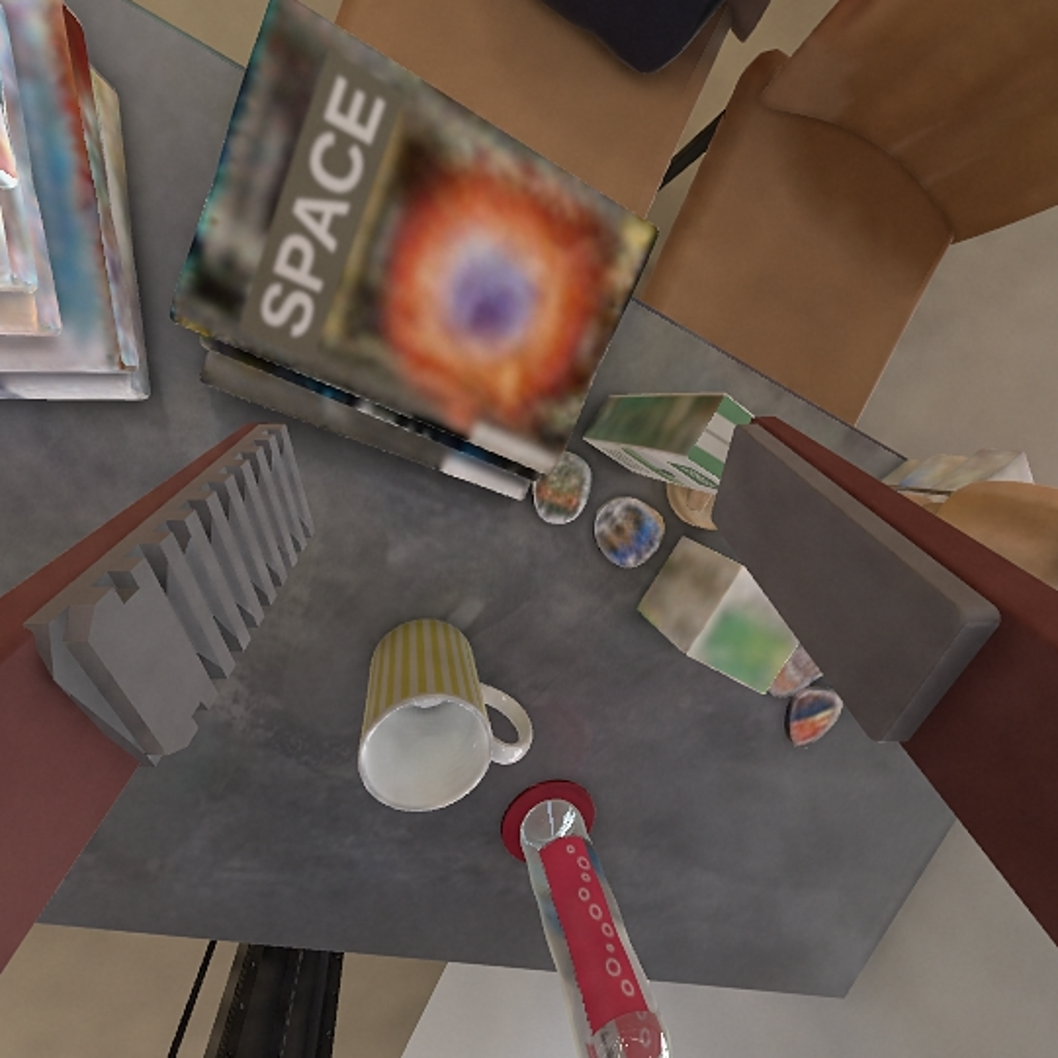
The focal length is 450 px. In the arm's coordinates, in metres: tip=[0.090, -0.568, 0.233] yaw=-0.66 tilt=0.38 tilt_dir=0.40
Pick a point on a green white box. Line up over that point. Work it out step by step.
Green white box: at (679, 597)
Going straight down, the gripper lands at: (436, 420)
Error right in the picture: about 0.180 m
Error up in the picture: about -0.139 m
Picture right, in the arm's axes = (cos(yaw), sin(yaw)) = (cos(-0.66), sin(-0.66)) = (0.790, -0.613)
Picture up, in the arm's axes = (-sin(yaw), cos(yaw)) = (0.613, 0.790)
Move = error right * picture right + error up * picture up = 0.180 * (0.790, -0.613) + (-0.139) * (0.613, 0.790) = (0.057, -0.220) m
Goal = tip + move = (0.090, -0.568) + (0.057, -0.220) = (0.147, -0.788) m
Distance to move = sqrt(0.057^2 + (-0.220)^2) = 0.227 m
Already lined up (within 0.02 m)? 0.227 >= 0.02, so no
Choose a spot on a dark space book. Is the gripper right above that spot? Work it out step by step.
Dark space book: at (509, 270)
Going straight down, the gripper lands at: (436, 420)
Error right in the picture: about 0.045 m
Error up in the picture: about 0.086 m
Picture right, in the arm's axes = (cos(yaw), sin(yaw)) = (cos(-0.66), sin(-0.66)) = (0.790, -0.613)
Picture up, in the arm's axes = (-sin(yaw), cos(yaw)) = (0.613, 0.790)
Move = error right * picture right + error up * picture up = 0.045 * (0.790, -0.613) + 0.086 * (0.613, 0.790) = (0.088, 0.040) m
Goal = tip + move = (0.090, -0.568) + (0.088, 0.040) = (0.178, -0.528) m
Distance to move = sqrt(0.088^2 + 0.040^2) = 0.097 m
Lined up (within 0.02 m)? 0.097 >= 0.02, so no
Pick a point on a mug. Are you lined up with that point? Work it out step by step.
Mug: at (423, 746)
Going straight down, the gripper lands at: (436, 420)
Error right in the picture: about -0.019 m
Error up in the picture: about -0.226 m
Picture right, in the arm's axes = (cos(yaw), sin(yaw)) = (cos(-0.66), sin(-0.66)) = (0.790, -0.613)
Picture up, in the arm's axes = (-sin(yaw), cos(yaw)) = (0.613, 0.790)
Move = error right * picture right + error up * picture up = -0.019 * (0.790, -0.613) + (-0.226) * (0.613, 0.790) = (-0.154, -0.167) m
Goal = tip + move = (0.090, -0.568) + (-0.154, -0.167) = (-0.064, -0.735) m
Distance to move = sqrt((-0.154)^2 + (-0.167)^2) = 0.227 m
Lined up (within 0.02 m)? 0.227 >= 0.02, so no
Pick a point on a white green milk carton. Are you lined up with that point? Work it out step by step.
White green milk carton: at (689, 439)
Going straight down, the gripper lands at: (436, 420)
Error right in the picture: about 0.119 m
Error up in the picture: about -0.008 m
Picture right, in the arm's axes = (cos(yaw), sin(yaw)) = (cos(-0.66), sin(-0.66)) = (0.790, -0.613)
Picture up, in the arm's axes = (-sin(yaw), cos(yaw)) = (0.613, 0.790)
Move = error right * picture right + error up * picture up = 0.119 * (0.790, -0.613) + (-0.008) * (0.613, 0.790) = (0.089, -0.079) m
Goal = tip + move = (0.090, -0.568) + (0.089, -0.079) = (0.179, -0.647) m
Distance to move = sqrt(0.089^2 + (-0.079)^2) = 0.119 m
Lined up (within 0.02 m)? 0.119 >= 0.02, so no
